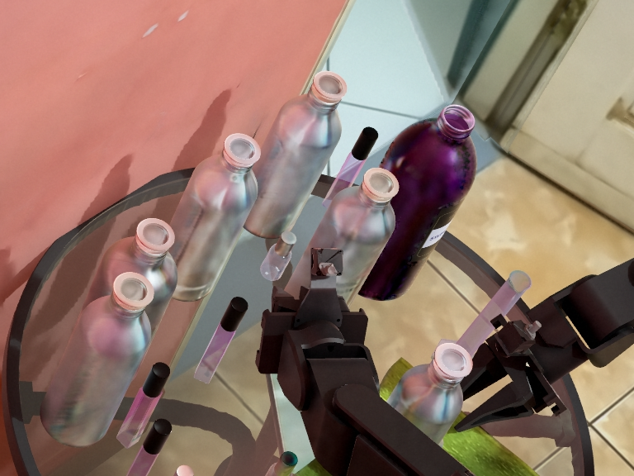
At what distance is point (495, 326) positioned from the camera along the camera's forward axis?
7.614 feet

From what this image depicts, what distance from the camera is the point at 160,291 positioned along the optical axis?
2.177 meters

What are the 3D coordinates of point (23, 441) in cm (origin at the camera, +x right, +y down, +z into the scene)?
(-27.6, 19.1, 222.0)

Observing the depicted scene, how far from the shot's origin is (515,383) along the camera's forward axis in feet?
7.492

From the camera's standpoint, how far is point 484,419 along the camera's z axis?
91.53 inches

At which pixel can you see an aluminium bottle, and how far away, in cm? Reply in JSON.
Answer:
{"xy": [85, 393], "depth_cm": 216.3}

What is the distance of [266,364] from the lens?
225.9 cm

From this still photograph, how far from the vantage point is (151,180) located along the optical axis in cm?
246.0

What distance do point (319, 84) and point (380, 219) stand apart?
150 mm

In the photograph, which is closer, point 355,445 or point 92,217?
point 355,445

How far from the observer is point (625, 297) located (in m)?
2.294

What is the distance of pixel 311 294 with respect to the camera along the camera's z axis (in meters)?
2.229

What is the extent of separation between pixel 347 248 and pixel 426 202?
0.313ft

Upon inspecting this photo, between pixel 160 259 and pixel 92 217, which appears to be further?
pixel 92 217

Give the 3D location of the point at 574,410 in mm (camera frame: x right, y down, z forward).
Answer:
(268, 179, 2463)

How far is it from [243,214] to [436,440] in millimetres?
287

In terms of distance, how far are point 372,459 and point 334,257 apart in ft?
0.708
